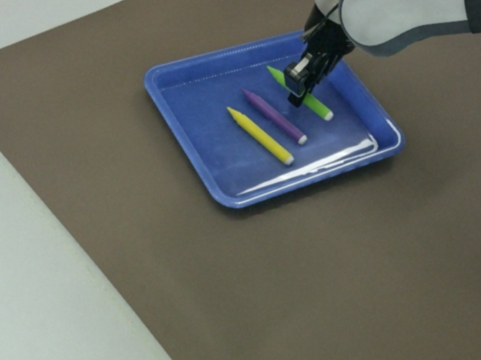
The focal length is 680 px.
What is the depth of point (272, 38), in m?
1.074
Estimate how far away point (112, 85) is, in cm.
101.1
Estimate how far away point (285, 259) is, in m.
0.884
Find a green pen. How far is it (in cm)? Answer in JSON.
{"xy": [314, 106], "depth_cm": 99.3}
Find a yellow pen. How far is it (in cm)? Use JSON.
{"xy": [260, 138], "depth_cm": 97.3}
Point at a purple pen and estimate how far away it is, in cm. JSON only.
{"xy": [259, 103], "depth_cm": 100.8}
